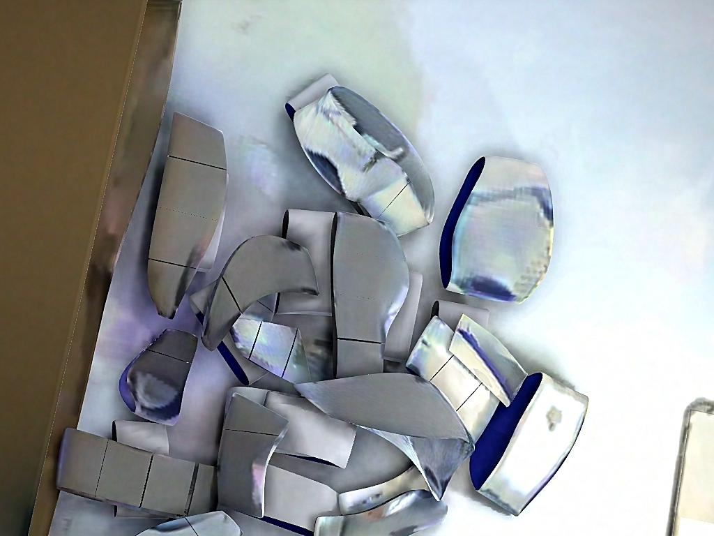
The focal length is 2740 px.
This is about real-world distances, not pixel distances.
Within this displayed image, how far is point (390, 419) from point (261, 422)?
0.070 meters

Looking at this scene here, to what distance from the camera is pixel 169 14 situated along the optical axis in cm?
155.2

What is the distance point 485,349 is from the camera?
1545 millimetres

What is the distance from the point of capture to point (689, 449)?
5.196 ft

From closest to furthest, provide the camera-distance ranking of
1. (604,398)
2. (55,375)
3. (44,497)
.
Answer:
(55,375) → (44,497) → (604,398)

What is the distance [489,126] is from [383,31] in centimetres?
8.4

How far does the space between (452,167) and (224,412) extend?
7.78 inches

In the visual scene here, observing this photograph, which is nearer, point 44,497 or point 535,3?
point 44,497

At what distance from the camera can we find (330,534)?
1512 mm

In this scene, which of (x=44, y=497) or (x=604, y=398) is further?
(x=604, y=398)

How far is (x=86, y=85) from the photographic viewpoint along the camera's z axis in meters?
1.127

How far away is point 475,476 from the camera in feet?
5.102

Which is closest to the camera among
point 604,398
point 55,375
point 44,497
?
point 55,375

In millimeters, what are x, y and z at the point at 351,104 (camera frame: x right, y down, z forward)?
(-3, -93, 1560)

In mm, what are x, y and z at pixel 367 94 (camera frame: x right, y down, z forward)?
(6, -101, 1592)

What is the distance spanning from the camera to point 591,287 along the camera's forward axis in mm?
1593

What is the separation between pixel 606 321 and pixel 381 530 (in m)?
0.186

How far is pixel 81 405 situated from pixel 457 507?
0.223 meters

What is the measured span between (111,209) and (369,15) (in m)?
0.198

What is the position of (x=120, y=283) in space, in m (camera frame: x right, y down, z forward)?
(-0.133, 0.009, 1.546)

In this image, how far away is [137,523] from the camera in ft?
4.992

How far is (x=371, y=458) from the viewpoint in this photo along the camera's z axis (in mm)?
1551
